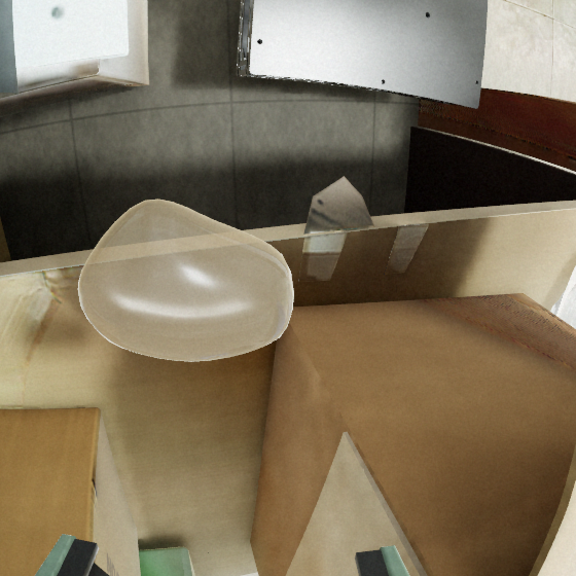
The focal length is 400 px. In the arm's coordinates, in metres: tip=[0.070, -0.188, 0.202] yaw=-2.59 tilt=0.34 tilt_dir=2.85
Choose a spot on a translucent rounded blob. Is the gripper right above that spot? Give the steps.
Translucent rounded blob: pixel (216, 270)
Going straight down, the gripper lands at: (189, 335)
Gap right in the image ~ 0.018 m
Gap up in the image ~ 0.035 m
Image right, in the arm's axes = (cos(yaw), sin(yaw)) = (cos(-2.59), sin(-2.59)) = (-0.852, -0.524)
Image up, in the arm's axes = (-sin(yaw), cos(yaw)) = (0.524, -0.852)
Move = gap right * image right + gap up * image up = 0.018 * (-0.852, -0.524) + 0.035 * (0.524, -0.852) = (0.003, -0.039) m
Goal = tip + move = (0.070, -0.188) + (0.003, -0.039) = (0.073, -0.227) m
Distance to move = sqrt(0.003**2 + (-0.039)**2) = 0.039 m
Lined up (within 0.02 m)? 0.039 >= 0.02, so no
